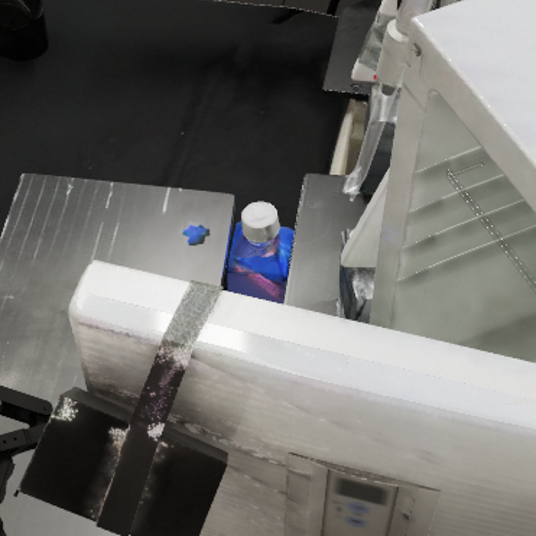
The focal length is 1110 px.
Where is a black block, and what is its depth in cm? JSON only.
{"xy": [87, 418], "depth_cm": 58.4}
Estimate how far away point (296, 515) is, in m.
0.671
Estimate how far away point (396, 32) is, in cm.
99.8
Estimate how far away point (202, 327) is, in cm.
57.2
